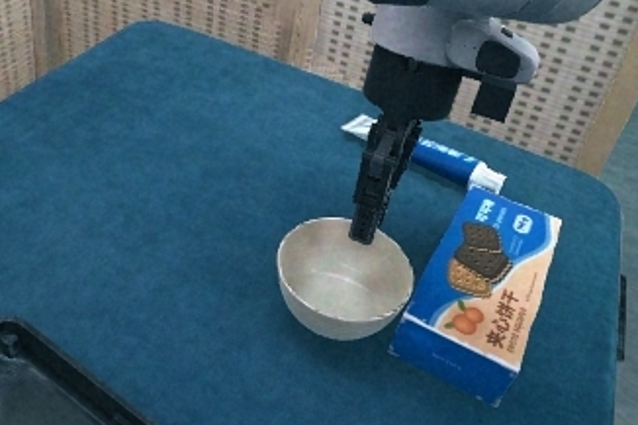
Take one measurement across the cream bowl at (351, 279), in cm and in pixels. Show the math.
True span ~ 11.9 cm
Edge pixels: (278, 279), (412, 279)
Apparent span = 412 - 278 = 134 px
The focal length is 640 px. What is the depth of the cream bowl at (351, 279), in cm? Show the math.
Distance = focal length * true span / apparent span = 640 * 11.9 / 134 = 56.8 cm
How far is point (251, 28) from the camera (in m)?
1.073
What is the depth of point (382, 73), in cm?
50.8
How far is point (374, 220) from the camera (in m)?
0.559
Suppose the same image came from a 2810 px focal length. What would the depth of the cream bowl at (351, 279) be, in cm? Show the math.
Distance = focal length * true span / apparent span = 2810 * 11.9 / 134 = 249.5 cm
